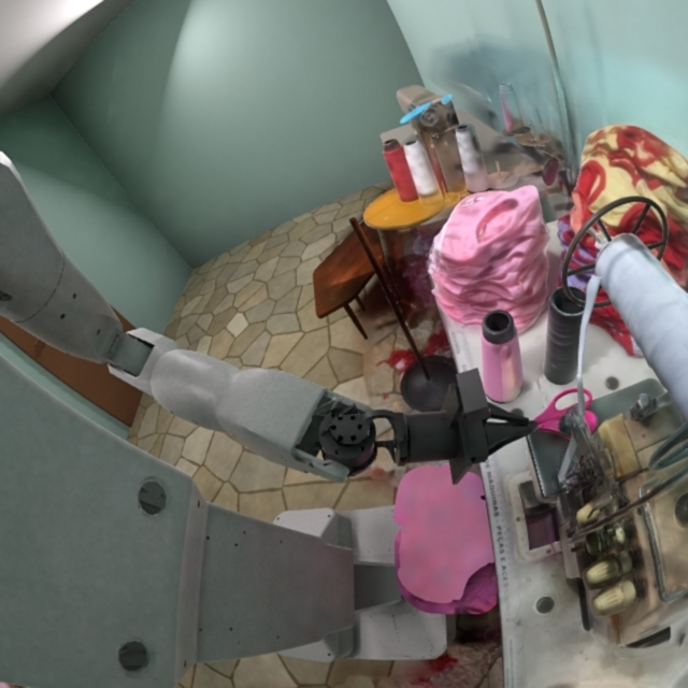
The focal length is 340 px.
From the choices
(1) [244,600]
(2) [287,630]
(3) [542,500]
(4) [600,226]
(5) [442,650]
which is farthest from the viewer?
(5) [442,650]

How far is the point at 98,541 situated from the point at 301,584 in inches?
13.68

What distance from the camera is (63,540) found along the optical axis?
0.119m

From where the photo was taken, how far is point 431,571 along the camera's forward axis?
0.475m

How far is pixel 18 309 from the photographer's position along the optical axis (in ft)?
0.799

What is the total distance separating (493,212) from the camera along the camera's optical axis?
53.8 cm

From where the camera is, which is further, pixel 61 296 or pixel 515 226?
pixel 515 226

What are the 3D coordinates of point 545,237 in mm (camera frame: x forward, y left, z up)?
(481, -343, 182)

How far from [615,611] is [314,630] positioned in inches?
15.77

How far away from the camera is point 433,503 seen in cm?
54.8

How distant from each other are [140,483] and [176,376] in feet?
0.854

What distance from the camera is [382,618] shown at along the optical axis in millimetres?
736

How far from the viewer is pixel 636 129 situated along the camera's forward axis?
0.332 meters

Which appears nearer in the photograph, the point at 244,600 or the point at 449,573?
the point at 244,600

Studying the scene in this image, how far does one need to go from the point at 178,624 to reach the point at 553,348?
0.541 m

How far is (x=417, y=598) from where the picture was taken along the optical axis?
1.519 feet

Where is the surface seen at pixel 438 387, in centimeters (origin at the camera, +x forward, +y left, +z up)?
(136.1, -39.4, -18.2)
